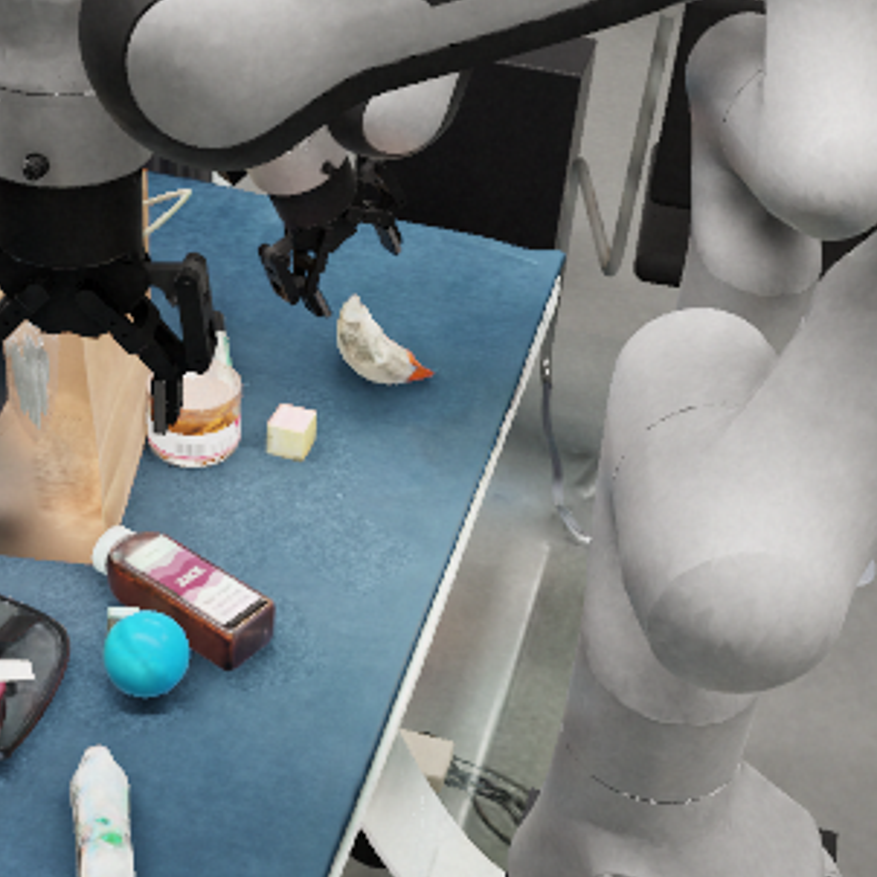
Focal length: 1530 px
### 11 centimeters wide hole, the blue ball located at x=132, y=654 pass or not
yes

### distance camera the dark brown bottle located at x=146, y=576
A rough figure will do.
118 centimeters

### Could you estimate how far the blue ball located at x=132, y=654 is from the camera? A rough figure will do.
110 centimeters

